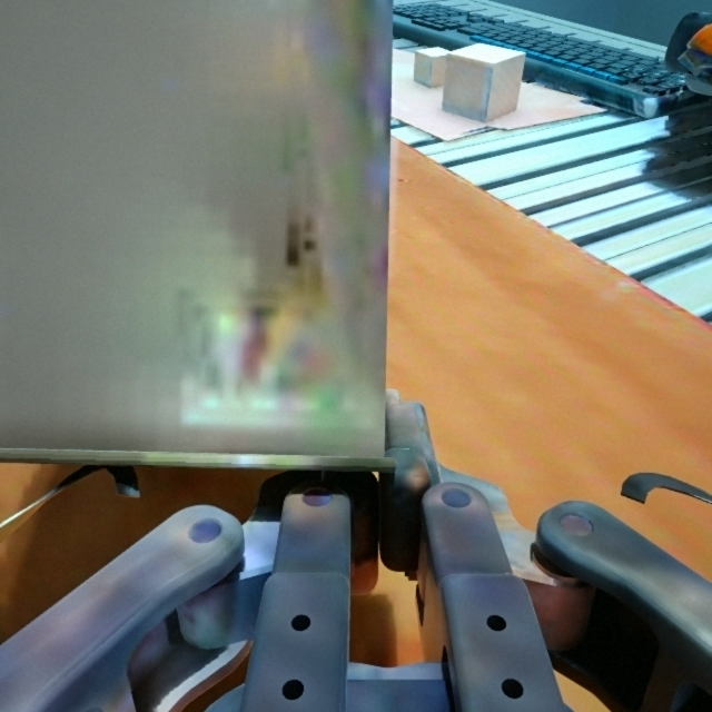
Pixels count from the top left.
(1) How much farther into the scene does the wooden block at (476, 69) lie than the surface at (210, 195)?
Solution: Around 15.0 inches
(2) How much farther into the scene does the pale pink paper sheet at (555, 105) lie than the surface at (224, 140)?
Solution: Around 17.3 inches
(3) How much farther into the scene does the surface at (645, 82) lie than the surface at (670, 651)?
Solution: Around 18.4 inches
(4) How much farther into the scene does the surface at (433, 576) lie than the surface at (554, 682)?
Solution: Around 0.9 inches
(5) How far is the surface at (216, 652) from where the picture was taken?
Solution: Around 4.0 inches
